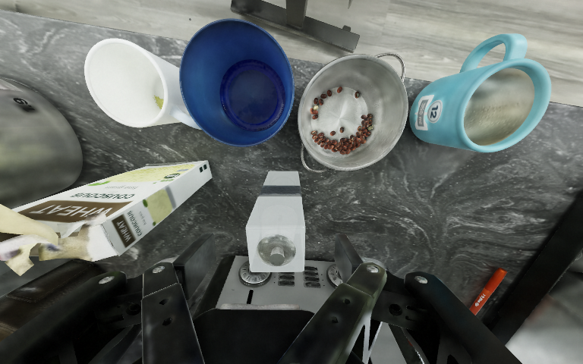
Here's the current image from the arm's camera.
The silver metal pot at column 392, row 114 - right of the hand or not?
yes
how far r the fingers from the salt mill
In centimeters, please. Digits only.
2.0
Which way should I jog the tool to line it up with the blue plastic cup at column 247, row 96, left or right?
left
